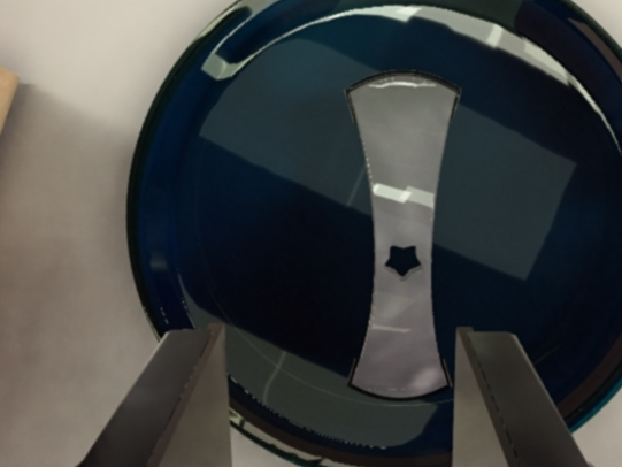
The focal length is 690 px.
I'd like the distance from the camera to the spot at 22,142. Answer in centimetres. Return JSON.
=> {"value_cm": 17.2}
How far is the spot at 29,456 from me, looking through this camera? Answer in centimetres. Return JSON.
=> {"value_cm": 19.4}
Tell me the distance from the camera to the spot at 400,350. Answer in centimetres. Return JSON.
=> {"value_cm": 13.2}
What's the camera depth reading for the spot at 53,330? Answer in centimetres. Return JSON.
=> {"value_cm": 18.4}
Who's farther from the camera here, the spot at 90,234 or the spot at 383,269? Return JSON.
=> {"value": "spot at 90,234"}
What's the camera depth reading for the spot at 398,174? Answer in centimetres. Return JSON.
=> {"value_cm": 12.2}
